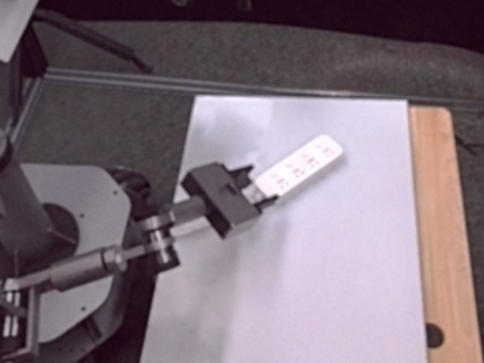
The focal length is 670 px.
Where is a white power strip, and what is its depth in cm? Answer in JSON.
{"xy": [309, 162], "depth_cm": 142.8}
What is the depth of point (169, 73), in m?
2.626
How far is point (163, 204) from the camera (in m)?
2.204
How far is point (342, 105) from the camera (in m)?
1.570
